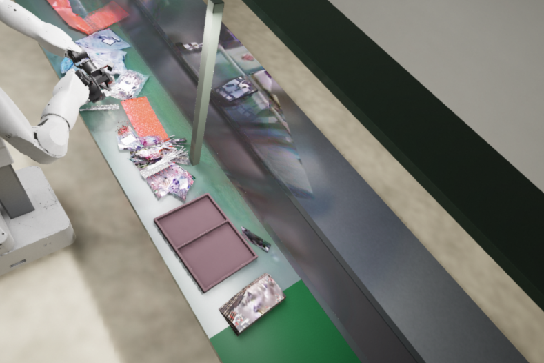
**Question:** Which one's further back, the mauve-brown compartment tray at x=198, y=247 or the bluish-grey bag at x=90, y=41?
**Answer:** bluish-grey bag

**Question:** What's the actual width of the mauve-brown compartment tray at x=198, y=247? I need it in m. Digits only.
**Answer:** 0.29

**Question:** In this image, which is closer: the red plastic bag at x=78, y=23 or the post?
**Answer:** post

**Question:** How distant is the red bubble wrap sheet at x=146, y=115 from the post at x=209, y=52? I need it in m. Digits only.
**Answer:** 0.77

